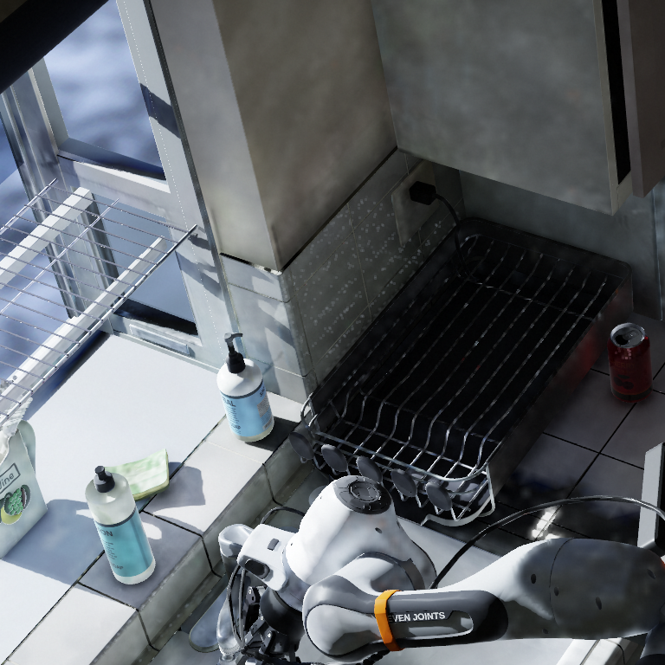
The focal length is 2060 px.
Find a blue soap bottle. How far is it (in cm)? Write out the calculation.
Location: (116, 506)
Edges: (99, 536), (141, 522)
Size in pixels = sqrt((141 - 99)^2 + (536 - 522)^2) = 44 px
Real size: about 6.2 cm
Distance = focal length * real size / size in pixels = 2060 * 6.2 / 44 = 290.3 cm
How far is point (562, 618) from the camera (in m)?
2.209
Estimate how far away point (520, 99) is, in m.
2.932
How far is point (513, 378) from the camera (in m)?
3.263
